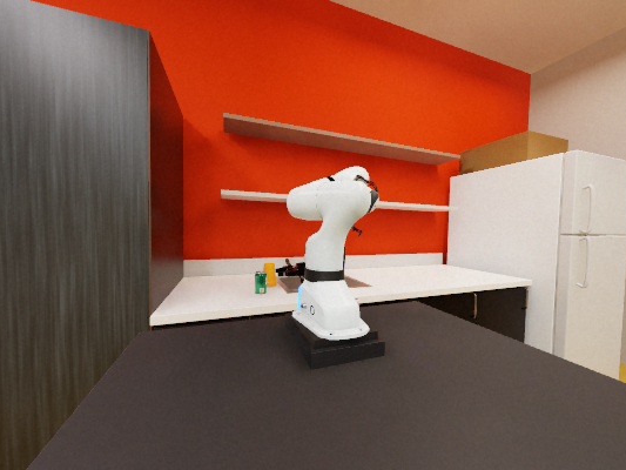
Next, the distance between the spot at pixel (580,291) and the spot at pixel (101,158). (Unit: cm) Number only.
245
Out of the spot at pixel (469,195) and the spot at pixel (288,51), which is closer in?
spot at pixel (288,51)
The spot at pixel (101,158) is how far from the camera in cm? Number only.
65
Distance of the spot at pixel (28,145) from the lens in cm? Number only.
58
